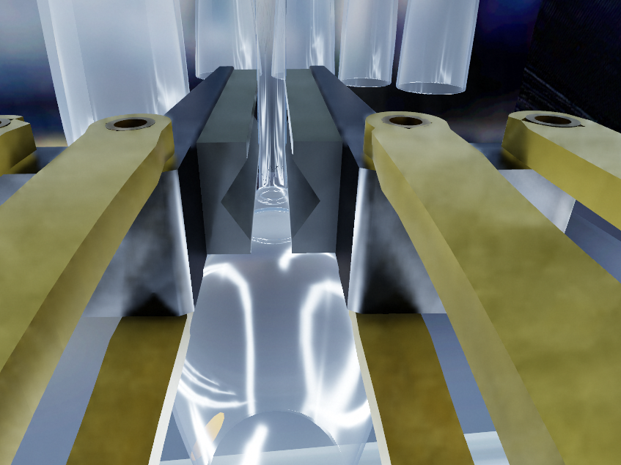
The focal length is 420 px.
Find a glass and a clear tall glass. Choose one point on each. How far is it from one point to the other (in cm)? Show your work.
Glass: pixel (435, 26), depth ≈ 46.3 cm
Clear tall glass: pixel (92, 33), depth ≈ 17.6 cm
Offset across the image ≈ 27.8 cm
Depth offset = 46.3 - 17.6 = 28.7 cm
Straight-line distance = √(offset across the image² + depth offset²) = √(27.8² + 28.7²) = 40.0 cm
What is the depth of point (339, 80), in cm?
10.2
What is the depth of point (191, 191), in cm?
6.0
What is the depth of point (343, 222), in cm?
6.4
